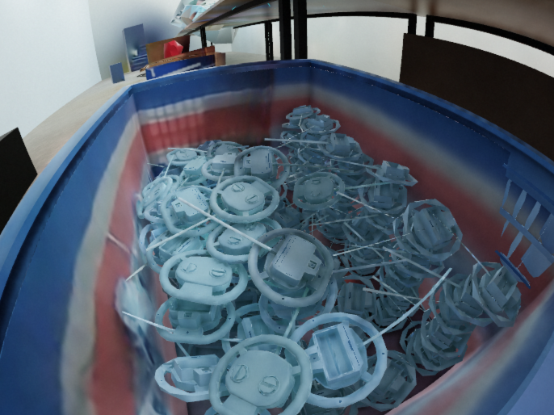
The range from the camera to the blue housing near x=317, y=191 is 0.463 m.
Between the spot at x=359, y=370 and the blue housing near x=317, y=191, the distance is 0.327 m.
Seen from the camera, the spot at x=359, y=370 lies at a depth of 0.185 m.
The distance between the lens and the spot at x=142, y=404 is 0.208 m.
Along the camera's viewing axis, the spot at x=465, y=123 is 0.312 m out.
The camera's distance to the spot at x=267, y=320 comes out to 0.291 m.
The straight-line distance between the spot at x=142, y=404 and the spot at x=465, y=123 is 0.598 m.
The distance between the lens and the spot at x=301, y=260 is 0.278 m.
